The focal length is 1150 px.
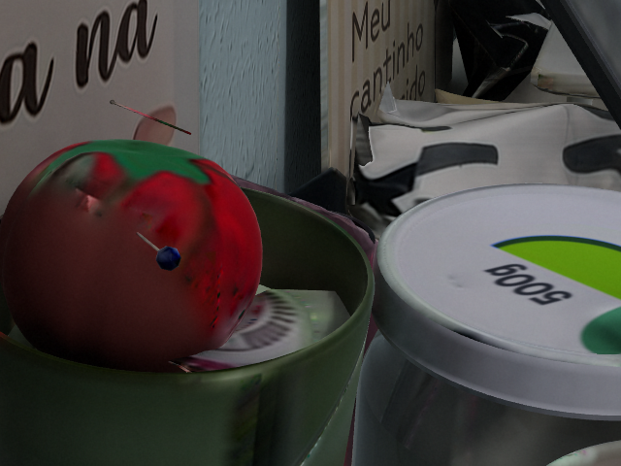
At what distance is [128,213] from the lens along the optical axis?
0.194 metres

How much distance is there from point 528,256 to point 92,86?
12.9cm

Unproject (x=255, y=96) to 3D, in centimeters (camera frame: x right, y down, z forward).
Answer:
(-2.1, -5.3, 44.6)

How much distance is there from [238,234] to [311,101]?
1.063ft

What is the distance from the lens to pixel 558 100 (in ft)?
2.376

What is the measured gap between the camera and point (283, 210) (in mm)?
255

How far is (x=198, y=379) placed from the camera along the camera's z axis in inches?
7.50

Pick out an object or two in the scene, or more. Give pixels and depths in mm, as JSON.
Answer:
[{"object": "red tomato pincushion", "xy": [96, 263], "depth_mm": 193}]

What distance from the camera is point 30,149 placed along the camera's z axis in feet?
0.915

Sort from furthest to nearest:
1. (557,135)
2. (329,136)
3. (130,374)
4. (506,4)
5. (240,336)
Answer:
1. (506,4)
2. (557,135)
3. (329,136)
4. (240,336)
5. (130,374)

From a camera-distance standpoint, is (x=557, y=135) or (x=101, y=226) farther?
(x=557, y=135)

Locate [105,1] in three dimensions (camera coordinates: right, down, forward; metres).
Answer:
(-0.054, -0.061, 0.305)

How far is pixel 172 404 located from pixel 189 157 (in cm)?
4.8

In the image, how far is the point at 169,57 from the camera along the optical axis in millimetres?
350

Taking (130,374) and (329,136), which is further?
(329,136)

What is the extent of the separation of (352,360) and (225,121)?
217 millimetres

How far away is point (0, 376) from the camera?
7.87 inches

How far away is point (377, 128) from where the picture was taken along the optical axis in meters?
0.524
